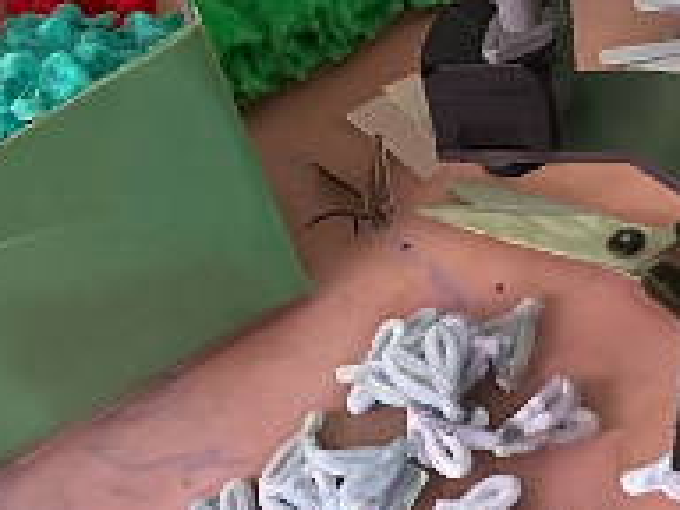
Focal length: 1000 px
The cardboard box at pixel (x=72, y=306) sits 39.0 cm from the camera.
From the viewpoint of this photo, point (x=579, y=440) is 35.6 cm away.
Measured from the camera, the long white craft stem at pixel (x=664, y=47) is 47.8 cm away.
